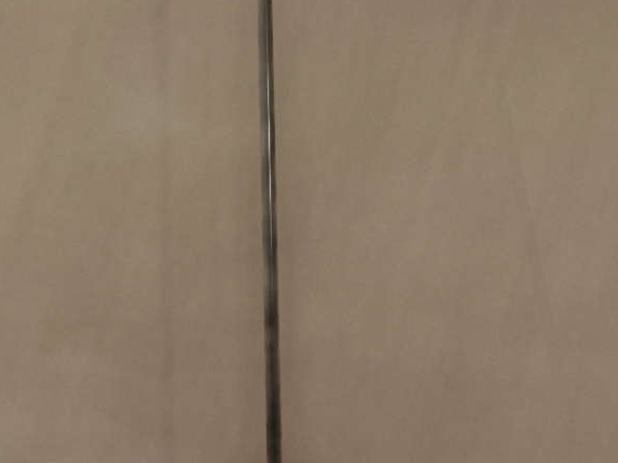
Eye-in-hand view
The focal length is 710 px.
Question: The point at (9, 399) is how far from the camera? A rough figure will do. Tell me briefly.
Answer: Somewhere near 16 cm.

Question: the depth at the point at (294, 455)? A rough figure will do. Tell me briefly.
Answer: Close to 16 cm.

Question: What depth would a depth sensor at the camera report for the point at (283, 312)? A rough figure will do. Tell me briefly.
Answer: That's 17 cm.

Question: If I drew a straight line from the point at (566, 271) to the point at (350, 65), how long would it be? A rough figure will do. Tell me briefly.
Answer: It comes to 7 cm.

Question: Please report the distance between the lens and the point at (339, 84). A rough figure will do. Tell me briefly.
Answer: It's roughly 17 cm from the lens.

Question: Compute the depth of the point at (350, 65) in camera coordinates. A rough figure will do. Tell me briefly.
Answer: Approximately 17 cm.

